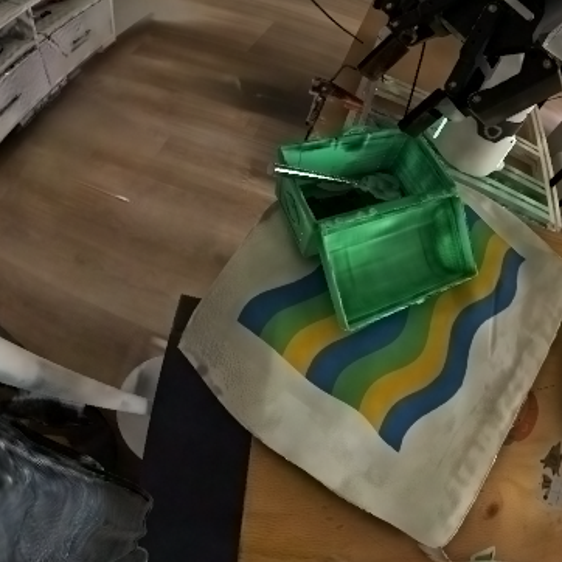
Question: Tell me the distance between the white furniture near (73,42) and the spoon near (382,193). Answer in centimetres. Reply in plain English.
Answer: About 193.6 cm apart.

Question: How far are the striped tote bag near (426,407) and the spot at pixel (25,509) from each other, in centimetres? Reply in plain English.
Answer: Somewhere around 28.2 cm.

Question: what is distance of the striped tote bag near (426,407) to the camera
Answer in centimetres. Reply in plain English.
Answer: It's 27.4 cm away.

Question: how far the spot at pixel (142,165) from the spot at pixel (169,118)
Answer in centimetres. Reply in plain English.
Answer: That's roughly 30.0 cm.

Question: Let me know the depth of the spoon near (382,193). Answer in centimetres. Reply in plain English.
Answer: Looks like 34.5 cm.

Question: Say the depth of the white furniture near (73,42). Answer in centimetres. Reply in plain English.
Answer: About 143.8 cm from the camera.

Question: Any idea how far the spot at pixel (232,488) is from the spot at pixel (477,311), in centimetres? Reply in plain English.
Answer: Around 60.9 cm, point to point.

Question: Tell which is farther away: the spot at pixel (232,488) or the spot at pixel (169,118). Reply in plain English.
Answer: Probably the spot at pixel (169,118).

